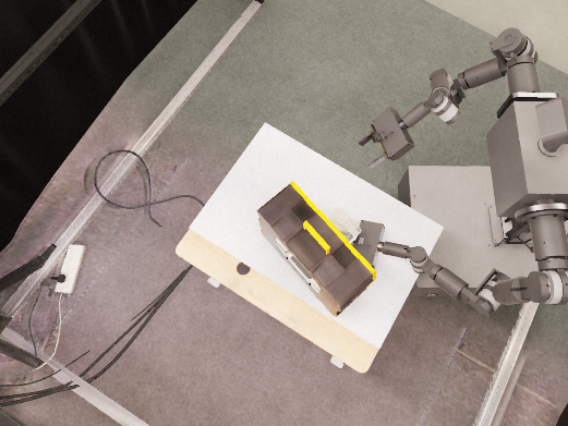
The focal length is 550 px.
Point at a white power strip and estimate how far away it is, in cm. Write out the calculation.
Position in the image: (63, 282)
Endpoints: (59, 292), (73, 245)
Size in the image = sqrt((73 - 59)^2 + (292 - 245)^2) = 49 px
True size: about 21.6 cm
Distance = focal length * true size / size in the image = 550 * 21.6 / 49 = 242.4 cm
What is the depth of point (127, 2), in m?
2.550
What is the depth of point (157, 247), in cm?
260.0
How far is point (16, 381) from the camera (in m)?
2.350
